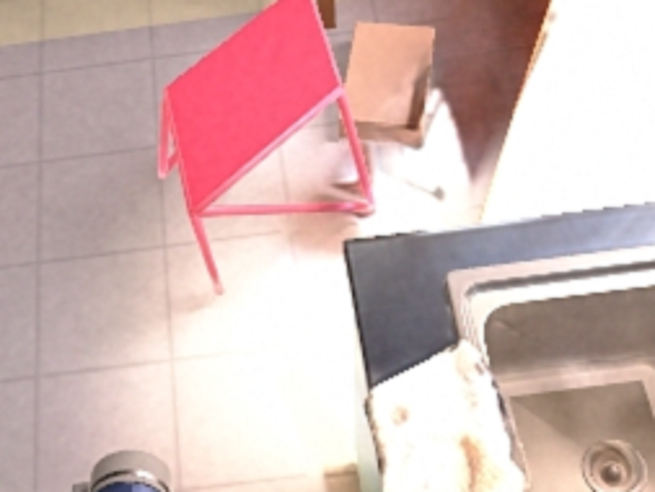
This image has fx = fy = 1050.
Tell me the distance from the viewpoint to point (387, 397). Report lengths in feet. around 4.6 ft
Estimate depth: point (454, 410). Report lengths in feet. around 4.5 ft
Measure point (506, 464) to point (555, 446), straight line. Report lengths in feet. around 0.8 ft
Quick check: how far is point (521, 293) from point (454, 410)? Report lengths in feet. around 0.7 ft
Say the depth of point (622, 420). Report lengths in feet. around 5.2 ft
Please determine how far apart point (534, 312) and point (622, 420) are. Report lengths in feet. around 0.8 ft
Depth to point (555, 446), please. Report lengths in feet. around 5.1 ft
Is point (534, 312) less than 2 ft from the camera? Return a boolean. false
